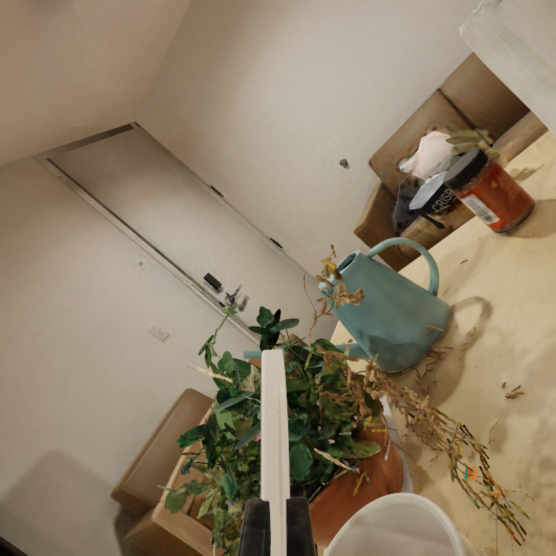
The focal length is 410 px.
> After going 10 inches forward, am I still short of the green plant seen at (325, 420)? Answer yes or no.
no
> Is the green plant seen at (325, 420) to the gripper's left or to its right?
right
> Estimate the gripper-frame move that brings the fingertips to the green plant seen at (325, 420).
1.6 inches right / 1.7 inches down / 8.3 inches forward
